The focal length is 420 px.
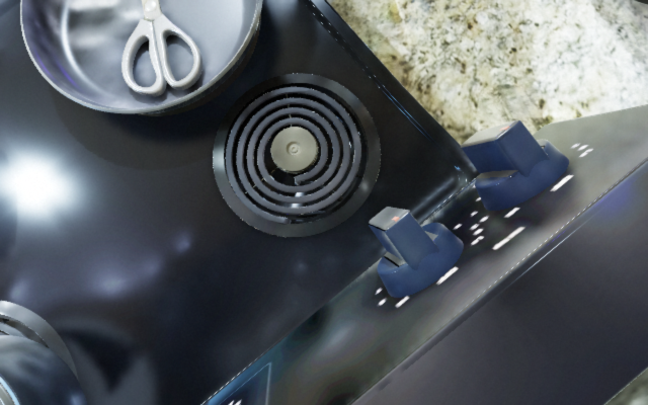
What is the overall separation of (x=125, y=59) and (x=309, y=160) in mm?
241

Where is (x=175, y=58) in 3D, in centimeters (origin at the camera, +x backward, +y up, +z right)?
(-48.9, 16.8, -17.3)

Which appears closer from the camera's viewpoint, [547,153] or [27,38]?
[547,153]

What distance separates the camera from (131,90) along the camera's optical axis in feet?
1.596

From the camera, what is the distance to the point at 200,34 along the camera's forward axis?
0.492 metres

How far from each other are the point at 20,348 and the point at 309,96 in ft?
1.311

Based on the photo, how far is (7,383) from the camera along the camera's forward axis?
1.168ft

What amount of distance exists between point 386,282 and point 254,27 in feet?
1.096

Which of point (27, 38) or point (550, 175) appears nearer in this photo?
point (550, 175)

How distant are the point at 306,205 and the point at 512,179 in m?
0.302

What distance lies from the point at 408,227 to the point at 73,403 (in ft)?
1.303

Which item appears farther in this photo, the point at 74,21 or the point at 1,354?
the point at 74,21

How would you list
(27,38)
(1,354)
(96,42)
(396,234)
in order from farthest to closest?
(96,42) > (27,38) > (1,354) > (396,234)

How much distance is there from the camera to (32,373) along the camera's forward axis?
1.288ft

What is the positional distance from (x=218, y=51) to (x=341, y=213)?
237mm

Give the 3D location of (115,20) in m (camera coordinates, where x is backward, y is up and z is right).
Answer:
(-0.502, 0.217, -0.249)

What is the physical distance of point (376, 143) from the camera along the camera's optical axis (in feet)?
1.536

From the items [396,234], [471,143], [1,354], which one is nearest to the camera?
[396,234]

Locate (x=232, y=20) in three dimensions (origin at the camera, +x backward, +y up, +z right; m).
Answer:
(-0.492, 0.213, -0.107)

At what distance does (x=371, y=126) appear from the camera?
1.548ft

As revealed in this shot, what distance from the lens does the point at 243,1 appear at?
1.624 ft

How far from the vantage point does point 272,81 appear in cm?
48.8

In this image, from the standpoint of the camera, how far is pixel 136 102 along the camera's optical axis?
1.583 feet
